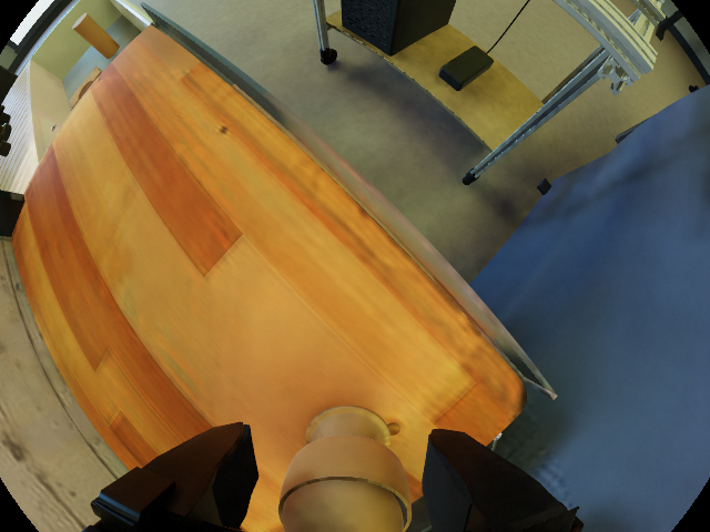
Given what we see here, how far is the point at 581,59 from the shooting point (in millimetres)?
688

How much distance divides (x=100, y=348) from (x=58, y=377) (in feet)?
0.245

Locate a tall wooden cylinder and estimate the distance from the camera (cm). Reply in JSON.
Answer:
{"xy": [113, 52], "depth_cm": 22.5}

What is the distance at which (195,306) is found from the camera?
0.128 meters

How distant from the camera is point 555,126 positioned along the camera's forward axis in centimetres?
67.7

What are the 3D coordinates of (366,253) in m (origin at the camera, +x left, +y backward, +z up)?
(-0.005, -0.128, 0.006)

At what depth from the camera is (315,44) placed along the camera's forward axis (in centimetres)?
68.6

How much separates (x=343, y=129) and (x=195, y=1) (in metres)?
1.016

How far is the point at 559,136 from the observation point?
0.676m

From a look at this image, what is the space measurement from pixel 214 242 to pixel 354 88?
0.734 meters

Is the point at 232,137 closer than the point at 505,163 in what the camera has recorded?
Yes

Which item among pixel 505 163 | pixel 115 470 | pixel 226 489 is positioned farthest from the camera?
pixel 505 163

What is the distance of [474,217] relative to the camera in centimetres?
67.0

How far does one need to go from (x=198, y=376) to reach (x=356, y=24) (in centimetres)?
68.8

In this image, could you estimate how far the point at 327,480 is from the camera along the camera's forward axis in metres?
0.070

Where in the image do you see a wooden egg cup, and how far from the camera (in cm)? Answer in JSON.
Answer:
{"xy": [338, 441], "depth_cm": 8.9}

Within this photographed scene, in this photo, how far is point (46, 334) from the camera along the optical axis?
0.417 feet

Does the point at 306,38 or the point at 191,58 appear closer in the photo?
the point at 191,58

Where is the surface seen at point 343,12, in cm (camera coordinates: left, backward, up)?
(2.6, -45.6, 56.3)
